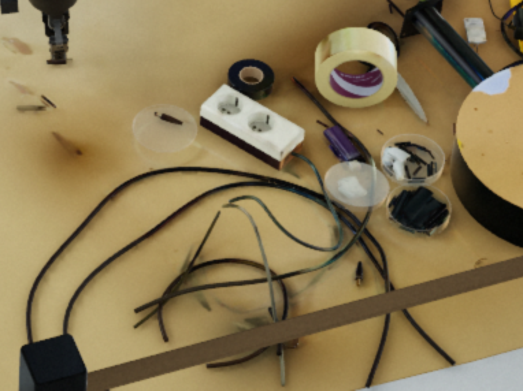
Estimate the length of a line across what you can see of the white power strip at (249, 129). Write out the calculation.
Real size ≈ 6.9 cm
Opposite edges: (239, 148), (263, 106)
Size in the image = sqrt((263 - 239)^2 + (148 - 106)^2) = 48 px
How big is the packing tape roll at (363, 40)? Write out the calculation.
Real size ≈ 11.7 cm
Opposite edges: (314, 67), (396, 67)
Size in the image = 396 - 314 = 82 px
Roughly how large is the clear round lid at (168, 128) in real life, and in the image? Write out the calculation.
Real size ≈ 9.4 cm
Opposite edges: (131, 128), (196, 128)
Size in the image = 196 - 131 = 65 px
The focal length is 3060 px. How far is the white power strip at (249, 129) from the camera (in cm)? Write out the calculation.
Depth = focal length * real size / size in the image = 3060 * 6.9 / 48 = 439.9 cm
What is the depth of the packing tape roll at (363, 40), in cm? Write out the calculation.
Depth = focal length * real size / size in the image = 3060 * 11.7 / 82 = 436.6 cm
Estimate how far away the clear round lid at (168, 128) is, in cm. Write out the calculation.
Depth = focal length * real size / size in the image = 3060 * 9.4 / 65 = 442.5 cm
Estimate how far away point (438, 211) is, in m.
4.28
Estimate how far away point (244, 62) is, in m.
4.46
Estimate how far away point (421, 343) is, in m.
4.12
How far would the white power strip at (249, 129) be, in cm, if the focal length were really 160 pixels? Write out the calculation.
Depth = focal length * real size / size in the image = 160 * 6.9 / 48 = 23.0 cm
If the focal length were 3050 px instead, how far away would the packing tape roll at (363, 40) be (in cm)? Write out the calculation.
Depth = focal length * real size / size in the image = 3050 * 11.7 / 82 = 435.2 cm
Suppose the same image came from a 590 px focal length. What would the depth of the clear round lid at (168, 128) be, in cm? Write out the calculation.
Depth = focal length * real size / size in the image = 590 * 9.4 / 65 = 85.3 cm
